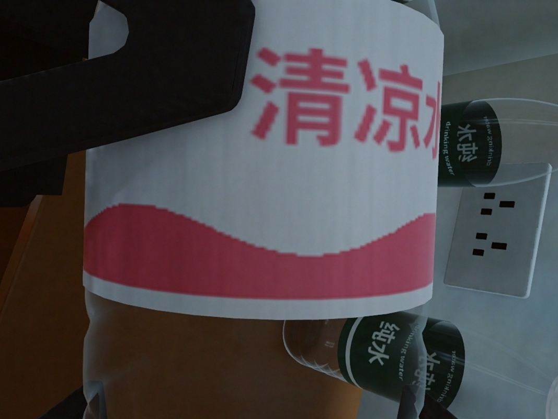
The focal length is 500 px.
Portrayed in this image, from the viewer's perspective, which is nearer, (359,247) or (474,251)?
(359,247)

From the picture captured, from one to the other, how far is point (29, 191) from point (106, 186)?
0.222ft

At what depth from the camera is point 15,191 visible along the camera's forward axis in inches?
4.96

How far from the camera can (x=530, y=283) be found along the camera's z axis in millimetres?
414

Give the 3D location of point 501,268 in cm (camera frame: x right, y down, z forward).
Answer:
(18.8, 5.0, 43.0)

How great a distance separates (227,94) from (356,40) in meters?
0.020

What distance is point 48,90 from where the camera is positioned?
6.5 centimetres

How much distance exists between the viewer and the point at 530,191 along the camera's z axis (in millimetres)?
434

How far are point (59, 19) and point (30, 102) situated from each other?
79 millimetres

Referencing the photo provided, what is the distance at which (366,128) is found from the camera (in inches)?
2.76

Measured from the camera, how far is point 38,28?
0.407ft

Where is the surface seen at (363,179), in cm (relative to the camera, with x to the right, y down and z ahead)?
(1.2, -0.4, 7.0)

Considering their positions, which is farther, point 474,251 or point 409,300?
point 474,251

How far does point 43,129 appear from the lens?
0.065m

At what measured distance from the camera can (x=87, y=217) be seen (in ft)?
0.273

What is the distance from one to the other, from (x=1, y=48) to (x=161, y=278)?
0.109 metres

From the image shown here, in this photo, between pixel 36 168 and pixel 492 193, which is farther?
pixel 492 193
